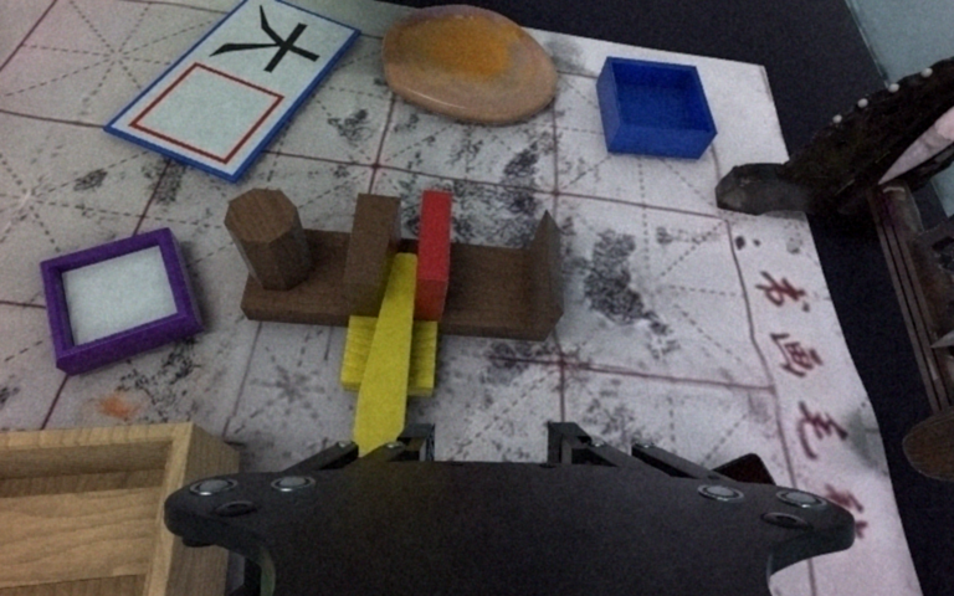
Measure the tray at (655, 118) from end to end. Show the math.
Physical span ≈ 6.5 cm
Edges: (598, 103), (711, 113)
Apparent span = sqrt((711 - 598)^2 + (113 - 103)^2) = 113 px
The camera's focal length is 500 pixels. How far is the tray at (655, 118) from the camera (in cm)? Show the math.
Distance = focal length * physical span / apparent span = 500 * 6.5 / 113 = 28.8 cm
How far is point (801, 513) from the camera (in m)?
0.064
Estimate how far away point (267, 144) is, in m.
0.264
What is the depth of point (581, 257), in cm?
26.2
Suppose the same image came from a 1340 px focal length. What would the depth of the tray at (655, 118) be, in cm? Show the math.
Distance = focal length * physical span / apparent span = 1340 * 6.5 / 113 = 77.1 cm
